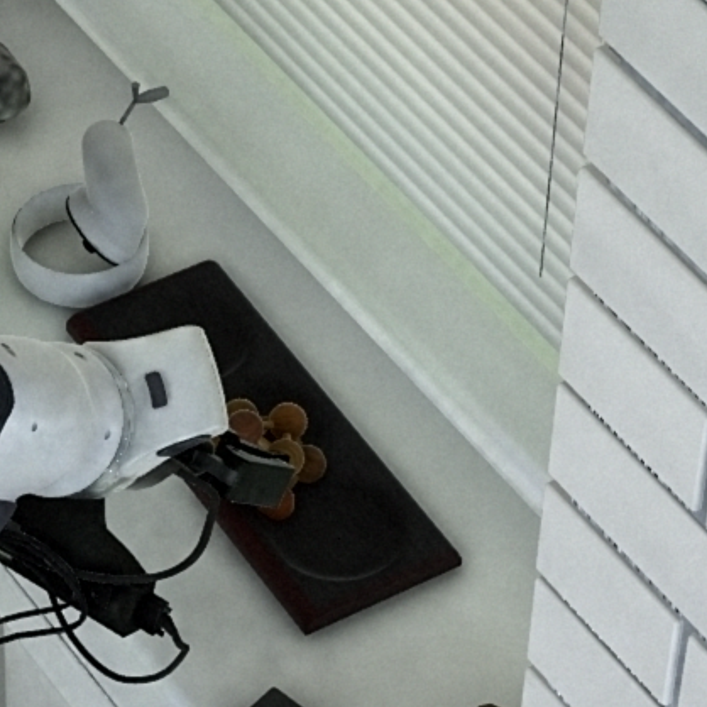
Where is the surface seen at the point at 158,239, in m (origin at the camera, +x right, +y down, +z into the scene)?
(-0.132, -0.077, 2.687)

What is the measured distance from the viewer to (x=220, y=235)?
2.691 meters

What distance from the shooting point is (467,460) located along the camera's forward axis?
2.557m

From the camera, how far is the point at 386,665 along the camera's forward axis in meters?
2.437

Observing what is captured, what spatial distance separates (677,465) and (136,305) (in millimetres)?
935

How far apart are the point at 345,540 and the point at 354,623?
6.5 centimetres

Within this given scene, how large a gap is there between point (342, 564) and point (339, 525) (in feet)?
0.109

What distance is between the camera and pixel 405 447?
256.4cm

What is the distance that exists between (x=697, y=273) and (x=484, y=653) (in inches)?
32.15

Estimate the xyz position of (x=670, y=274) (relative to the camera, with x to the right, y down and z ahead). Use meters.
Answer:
(0.133, -0.033, 1.674)

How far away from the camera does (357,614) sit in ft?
8.087

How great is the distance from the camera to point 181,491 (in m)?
2.530

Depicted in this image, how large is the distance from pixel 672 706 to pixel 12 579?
0.833 m

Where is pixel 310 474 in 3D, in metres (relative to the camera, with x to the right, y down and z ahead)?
(-0.027, 0.076, 2.512)

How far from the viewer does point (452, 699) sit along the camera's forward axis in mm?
2421

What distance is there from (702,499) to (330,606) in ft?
2.414

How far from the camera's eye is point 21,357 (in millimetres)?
2158

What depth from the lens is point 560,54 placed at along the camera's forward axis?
7.605 ft
